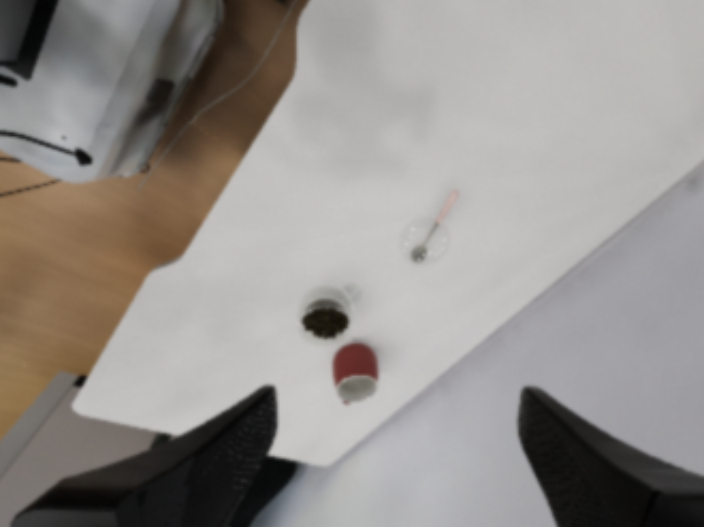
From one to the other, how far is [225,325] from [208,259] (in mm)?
137

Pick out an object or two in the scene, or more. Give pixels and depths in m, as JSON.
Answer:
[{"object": "clear round dish", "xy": [440, 248], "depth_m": 0.543}, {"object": "clear coffee cup", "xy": [344, 301], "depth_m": 0.519}, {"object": "red cup", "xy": [359, 372], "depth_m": 0.576}]

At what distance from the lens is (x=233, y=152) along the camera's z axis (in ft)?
3.912

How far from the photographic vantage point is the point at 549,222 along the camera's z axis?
52.7 cm

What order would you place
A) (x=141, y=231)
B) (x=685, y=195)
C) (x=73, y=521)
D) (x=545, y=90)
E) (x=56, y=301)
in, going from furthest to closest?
(x=56, y=301) > (x=141, y=231) > (x=685, y=195) > (x=545, y=90) > (x=73, y=521)

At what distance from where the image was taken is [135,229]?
1322mm

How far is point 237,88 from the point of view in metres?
1.098

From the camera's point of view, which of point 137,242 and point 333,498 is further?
point 137,242

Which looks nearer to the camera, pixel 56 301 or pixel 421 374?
pixel 421 374

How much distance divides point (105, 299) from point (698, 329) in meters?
1.830

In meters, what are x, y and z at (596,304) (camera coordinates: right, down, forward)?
(0.464, 0.078, 0.512)

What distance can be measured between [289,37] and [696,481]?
122.3cm

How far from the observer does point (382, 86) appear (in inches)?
16.80

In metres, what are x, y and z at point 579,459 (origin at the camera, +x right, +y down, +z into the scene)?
(0.066, 0.057, 0.075)

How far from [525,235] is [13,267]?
68.00 inches

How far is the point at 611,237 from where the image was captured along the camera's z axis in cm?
55.5

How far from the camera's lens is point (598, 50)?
402 millimetres

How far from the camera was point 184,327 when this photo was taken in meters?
0.610
